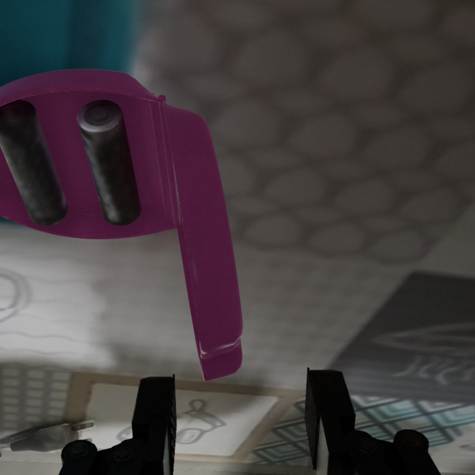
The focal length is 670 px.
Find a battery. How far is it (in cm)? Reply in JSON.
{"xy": [114, 199], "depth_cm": 21.7}
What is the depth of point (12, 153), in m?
0.199
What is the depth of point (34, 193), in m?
0.214
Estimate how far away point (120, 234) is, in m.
0.241
